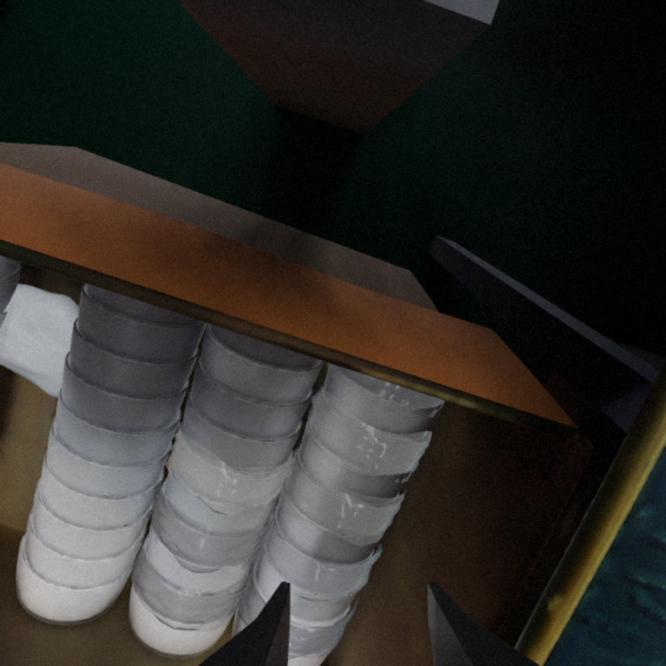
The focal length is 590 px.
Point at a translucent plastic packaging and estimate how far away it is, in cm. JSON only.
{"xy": [254, 490], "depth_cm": 55.8}
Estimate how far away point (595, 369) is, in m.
0.363
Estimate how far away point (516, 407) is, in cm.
35.9
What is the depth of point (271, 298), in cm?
39.6
